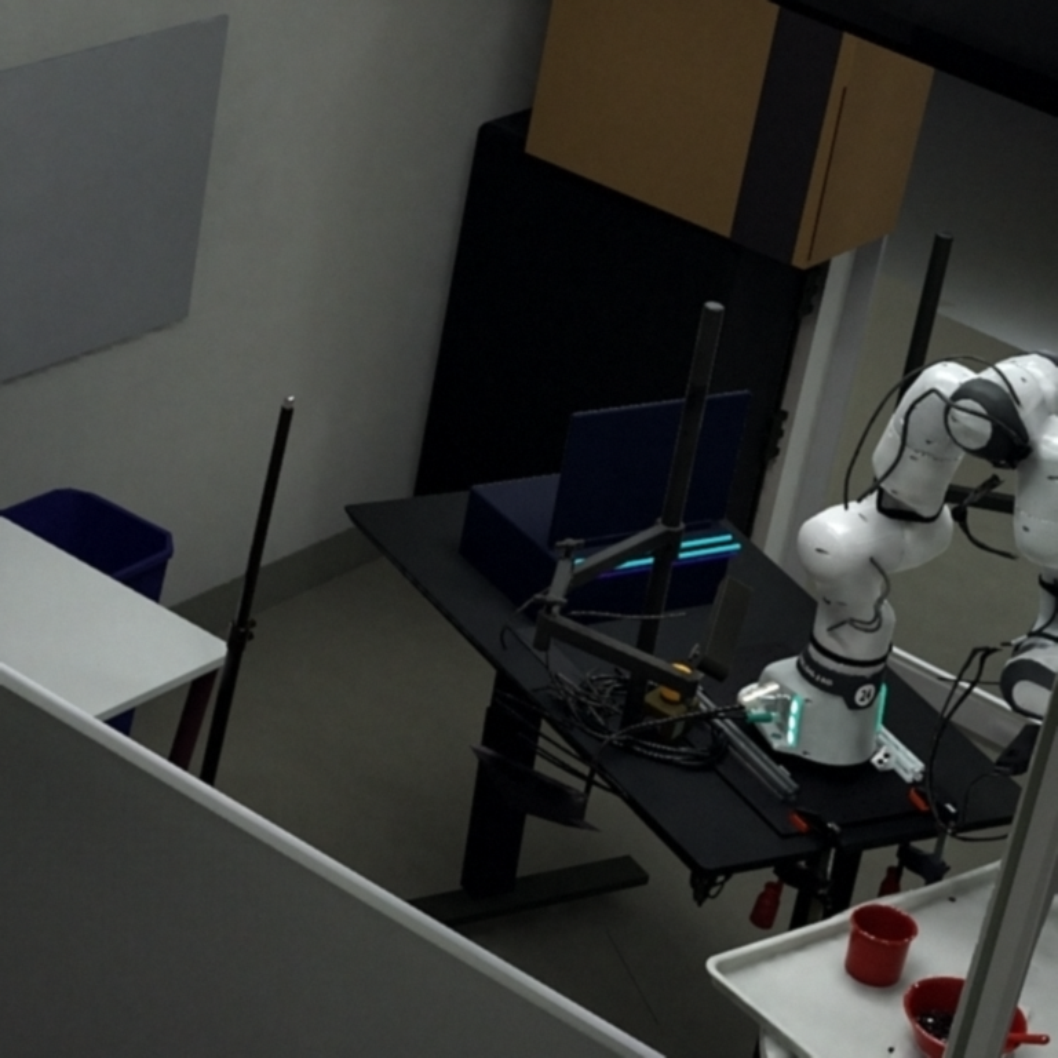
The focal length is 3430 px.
Tell me how wide the red mug at [879, 936] is. -> Around 0.3 ft.
Could you estimate how far the red mug at [879, 936] is from the camera? -> Around 15.2 ft.
